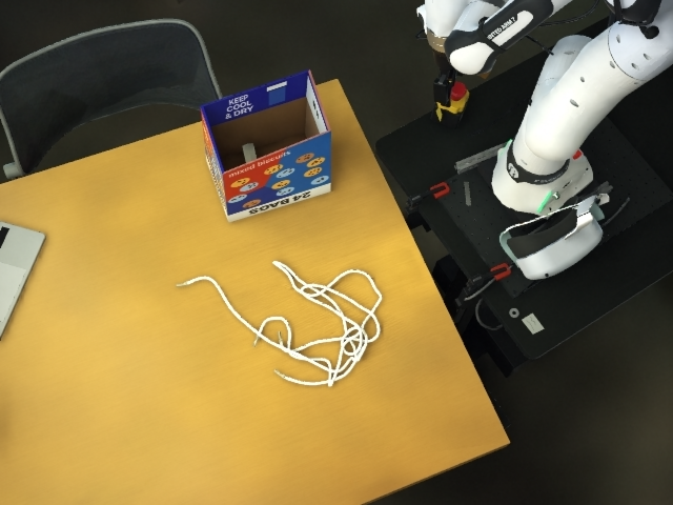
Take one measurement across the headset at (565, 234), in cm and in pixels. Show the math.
True size ≈ 20.8 cm
Endpoints: (513, 260), (604, 215)
Size in pixels = sqrt((604 - 513)^2 + (260 - 215)^2) = 102 px
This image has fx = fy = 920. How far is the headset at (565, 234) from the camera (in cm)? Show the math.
Depth = focal length * true size / size in pixels = 920 * 20.8 / 102 = 187.6 cm
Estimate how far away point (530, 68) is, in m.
2.159
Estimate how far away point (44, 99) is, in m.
1.964
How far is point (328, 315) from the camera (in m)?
1.919
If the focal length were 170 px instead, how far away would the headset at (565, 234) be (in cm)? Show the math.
Depth = focal length * true size / size in pixels = 170 * 20.8 / 102 = 34.7 cm
